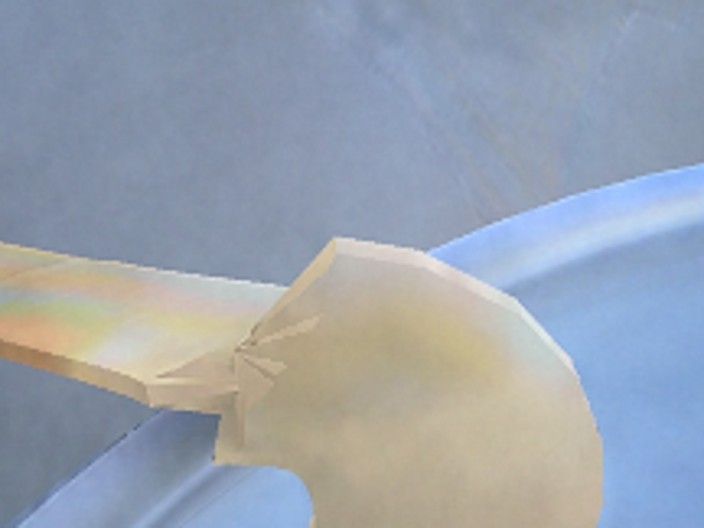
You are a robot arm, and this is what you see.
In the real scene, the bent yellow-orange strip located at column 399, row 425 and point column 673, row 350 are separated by 10.3 centimetres, point to point.
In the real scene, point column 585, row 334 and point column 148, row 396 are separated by 8.2 centimetres, point to point.
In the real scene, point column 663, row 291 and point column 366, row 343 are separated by 7.5 centimetres, point to point.
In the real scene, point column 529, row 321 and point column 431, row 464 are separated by 1.4 centimetres, point to point.
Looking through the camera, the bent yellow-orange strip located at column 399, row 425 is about 10.3 centimetres away.
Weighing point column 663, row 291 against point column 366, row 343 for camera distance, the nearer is point column 366, row 343.
